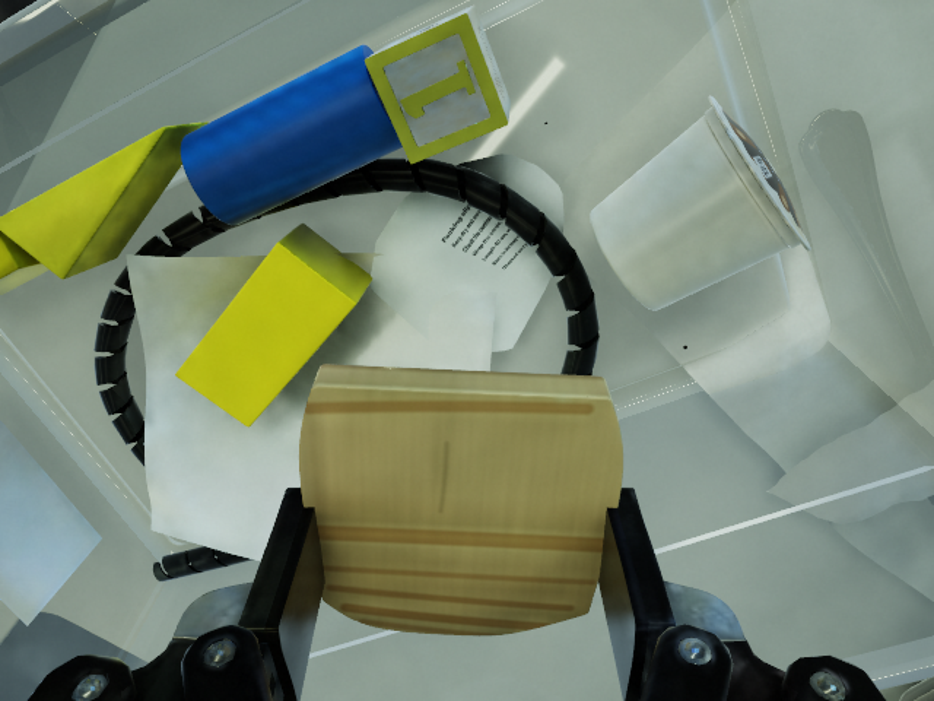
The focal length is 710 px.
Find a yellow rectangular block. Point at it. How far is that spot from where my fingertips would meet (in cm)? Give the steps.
Where the fingertips would meet: pixel (460, 505), depth ≈ 16.1 cm
Yellow rectangular block: pixel (234, 371), depth ≈ 22.9 cm
Ahead = object depth − fingertip depth = 22.9 − 16.1 = 6.8 cm
Right of the fingertips ≈ -7.4 cm
Down from the fingertips ≈ -2.8 cm
Straight-line distance = √(ahead² + right² + down²) = √(6.8² + (-7.4)² + (-2.8)²) = 10.4 cm
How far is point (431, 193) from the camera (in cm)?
21.8
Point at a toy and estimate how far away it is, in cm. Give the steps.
Position in the image: (418, 78)
Edges: (418, 30), (467, 141)
Size in the image = √((467 − 418)² + (141 − 30)²) = 121 px
Real size ≈ 3.0 cm
Depth = focal length × real size ÷ size in the image = 710 × 3.0 ÷ 121 = 17.6 cm
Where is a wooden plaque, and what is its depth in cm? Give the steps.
Position in the image: (383, 475)
Edges: (302, 495), (606, 509)
Size in the image = √((606 − 302)² + (509 − 495)²) = 304 px
Real size ≈ 6.2 cm
Depth = focal length × real size ÷ size in the image = 710 × 6.2 ÷ 304 = 14.5 cm
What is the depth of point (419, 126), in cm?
18.9
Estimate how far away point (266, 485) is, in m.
0.269
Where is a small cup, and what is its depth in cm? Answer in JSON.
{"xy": [686, 189], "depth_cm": 18.5}
